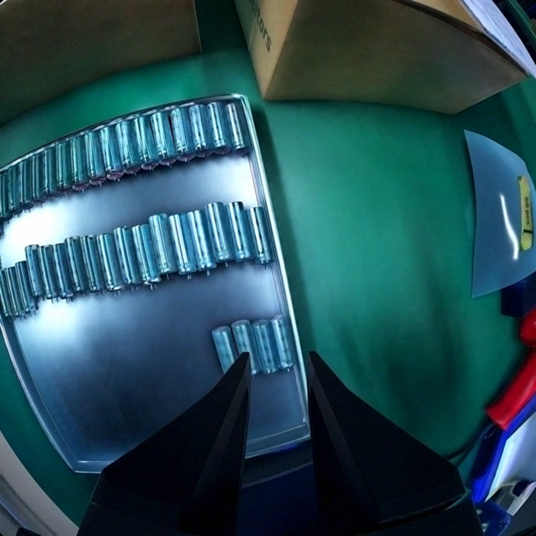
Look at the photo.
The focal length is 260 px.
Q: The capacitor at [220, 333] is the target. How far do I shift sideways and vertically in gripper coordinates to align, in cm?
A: 3.9 centimetres to the left, 3.4 centimetres down
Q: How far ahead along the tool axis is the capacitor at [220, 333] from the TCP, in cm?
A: 5.9 centimetres
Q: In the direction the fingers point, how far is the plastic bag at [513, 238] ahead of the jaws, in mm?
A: 150 millimetres
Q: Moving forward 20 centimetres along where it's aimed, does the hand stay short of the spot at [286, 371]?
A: no
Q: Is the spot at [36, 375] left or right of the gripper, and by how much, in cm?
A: 21.3 centimetres to the left
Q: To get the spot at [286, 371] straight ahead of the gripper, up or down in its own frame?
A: down
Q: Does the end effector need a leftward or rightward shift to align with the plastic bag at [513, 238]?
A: right
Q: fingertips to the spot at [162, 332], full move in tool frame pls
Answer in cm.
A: 8.6 centimetres to the left, 3.9 centimetres down, 6.2 centimetres forward
